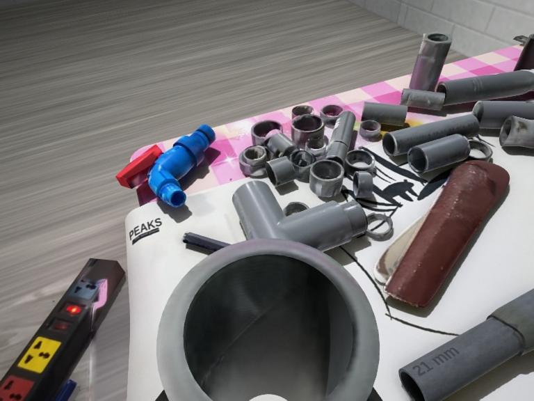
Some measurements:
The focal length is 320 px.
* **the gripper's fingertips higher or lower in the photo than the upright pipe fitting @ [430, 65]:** lower
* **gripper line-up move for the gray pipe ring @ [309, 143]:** right 4.1 cm, then up 0.1 cm
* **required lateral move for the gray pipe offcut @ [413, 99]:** right
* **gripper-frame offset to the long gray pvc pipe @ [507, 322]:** right 13.4 cm, then down 5.2 cm, then forward 7.0 cm
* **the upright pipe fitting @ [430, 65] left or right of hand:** right
